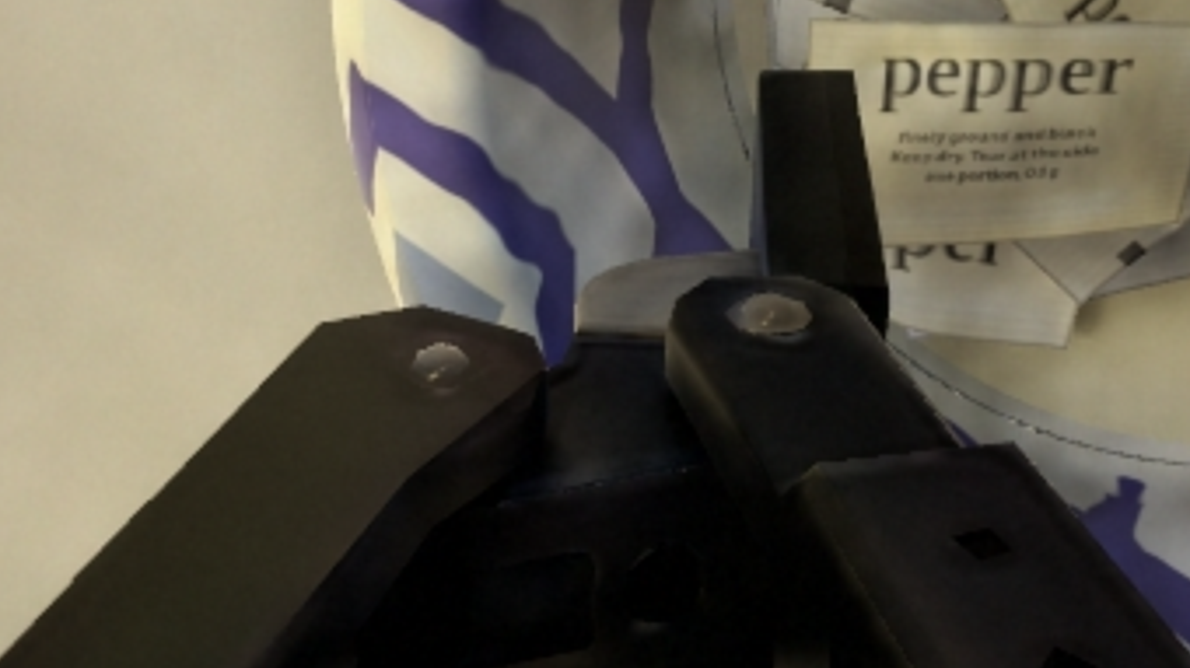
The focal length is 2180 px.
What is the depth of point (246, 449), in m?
0.109
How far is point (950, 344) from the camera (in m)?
0.211
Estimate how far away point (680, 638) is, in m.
0.125
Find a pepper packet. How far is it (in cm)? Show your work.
Position in the image: (999, 131)
Edges: (1014, 240), (1017, 21)
Size in pixels = sqrt((1017 - 1014)**2 + (240 - 21)**2) = 219 px
Real size ~ 2.0 cm
Depth = focal length * real size / size in pixels = 2180 * 2.0 / 219 = 19.9 cm
